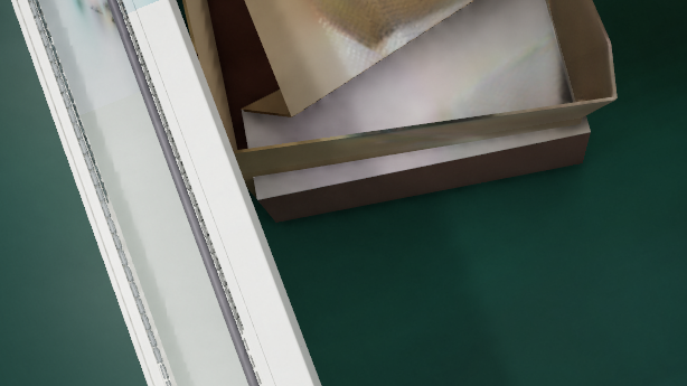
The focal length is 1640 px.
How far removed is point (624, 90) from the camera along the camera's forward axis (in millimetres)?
2461

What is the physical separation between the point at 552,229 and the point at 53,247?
89.9cm

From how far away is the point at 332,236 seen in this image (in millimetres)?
2463

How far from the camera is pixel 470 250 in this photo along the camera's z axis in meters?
2.440

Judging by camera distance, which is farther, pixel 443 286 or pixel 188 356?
pixel 443 286

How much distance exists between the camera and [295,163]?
222.7cm

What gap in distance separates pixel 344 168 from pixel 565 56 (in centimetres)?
33.8

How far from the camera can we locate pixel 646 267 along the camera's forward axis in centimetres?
241.1

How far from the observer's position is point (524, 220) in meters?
2.440

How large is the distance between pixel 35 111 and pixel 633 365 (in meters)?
1.011

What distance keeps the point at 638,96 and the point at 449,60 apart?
35.5 centimetres

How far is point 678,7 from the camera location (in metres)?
2.476

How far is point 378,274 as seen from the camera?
2.446m

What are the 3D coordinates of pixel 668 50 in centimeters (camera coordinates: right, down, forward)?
(48.7, -21.3, 246.6)

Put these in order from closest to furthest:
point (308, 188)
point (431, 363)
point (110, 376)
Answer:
point (110, 376) < point (308, 188) < point (431, 363)

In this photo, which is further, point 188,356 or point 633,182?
point 633,182

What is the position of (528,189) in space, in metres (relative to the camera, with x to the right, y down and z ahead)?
(0.276, -0.005, 2.448)
